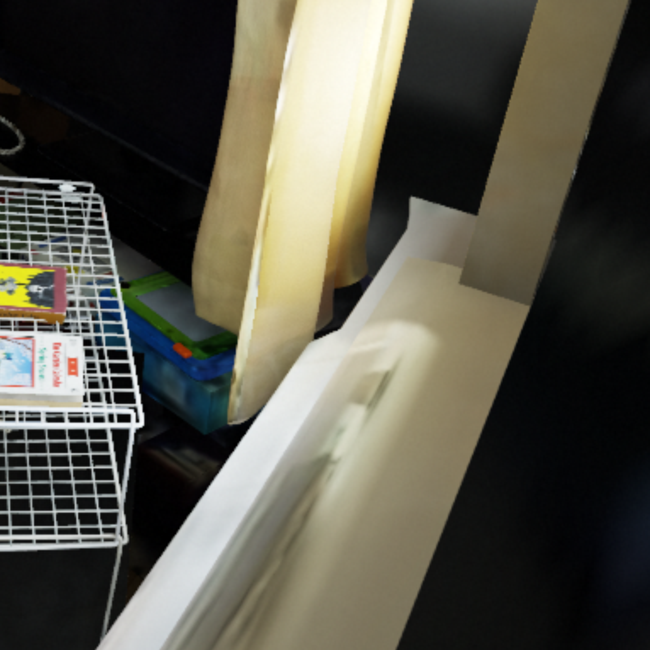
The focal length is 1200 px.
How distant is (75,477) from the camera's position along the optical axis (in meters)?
1.781

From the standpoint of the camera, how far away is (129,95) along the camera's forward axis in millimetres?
2369

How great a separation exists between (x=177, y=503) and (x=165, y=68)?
2.735ft

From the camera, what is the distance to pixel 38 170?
2407mm

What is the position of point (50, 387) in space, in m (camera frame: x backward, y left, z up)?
(-1.310, 0.304, -0.069)

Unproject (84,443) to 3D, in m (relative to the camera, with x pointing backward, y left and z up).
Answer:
(-1.852, 0.376, -0.186)

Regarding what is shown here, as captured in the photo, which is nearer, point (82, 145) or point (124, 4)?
point (124, 4)

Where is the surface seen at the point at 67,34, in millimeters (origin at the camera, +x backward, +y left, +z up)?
(-2433, 529, 596)

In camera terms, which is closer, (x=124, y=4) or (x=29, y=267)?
(x=29, y=267)

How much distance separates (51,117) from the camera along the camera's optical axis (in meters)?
2.634

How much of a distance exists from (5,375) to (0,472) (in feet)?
1.603

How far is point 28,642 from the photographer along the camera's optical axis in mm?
1501

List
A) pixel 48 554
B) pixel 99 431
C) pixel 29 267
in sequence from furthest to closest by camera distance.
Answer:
pixel 99 431 → pixel 48 554 → pixel 29 267

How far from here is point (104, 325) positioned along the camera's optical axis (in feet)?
7.451

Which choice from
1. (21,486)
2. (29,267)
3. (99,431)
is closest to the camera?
(29,267)

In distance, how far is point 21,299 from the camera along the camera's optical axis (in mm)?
1446

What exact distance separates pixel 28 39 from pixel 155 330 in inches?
29.81

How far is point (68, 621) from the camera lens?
1.542 m

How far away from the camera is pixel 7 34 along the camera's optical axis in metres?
2.568

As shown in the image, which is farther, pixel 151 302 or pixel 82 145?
pixel 82 145

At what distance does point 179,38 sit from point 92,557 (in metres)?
1.031

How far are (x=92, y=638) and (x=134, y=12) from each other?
4.109 ft

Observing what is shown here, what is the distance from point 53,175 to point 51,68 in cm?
26.3
